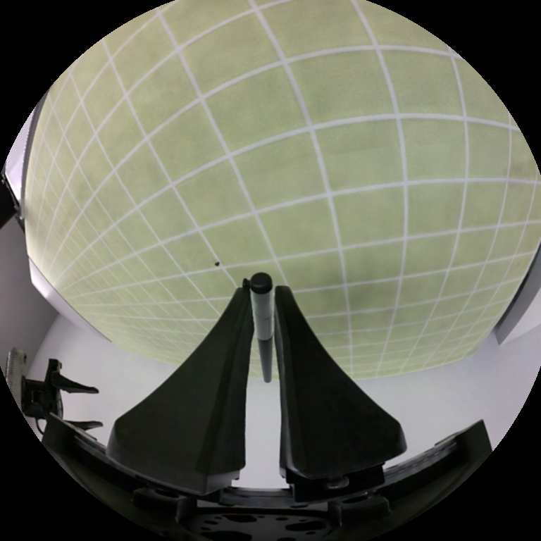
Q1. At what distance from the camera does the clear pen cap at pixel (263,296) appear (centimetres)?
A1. 7.9cm

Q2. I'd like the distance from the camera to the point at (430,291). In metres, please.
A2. 0.137m

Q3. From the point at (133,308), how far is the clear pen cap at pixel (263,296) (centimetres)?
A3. 31.2cm

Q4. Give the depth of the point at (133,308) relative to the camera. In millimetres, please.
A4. 280mm

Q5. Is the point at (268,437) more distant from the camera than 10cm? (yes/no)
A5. yes

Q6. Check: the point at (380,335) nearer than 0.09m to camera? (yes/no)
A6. no

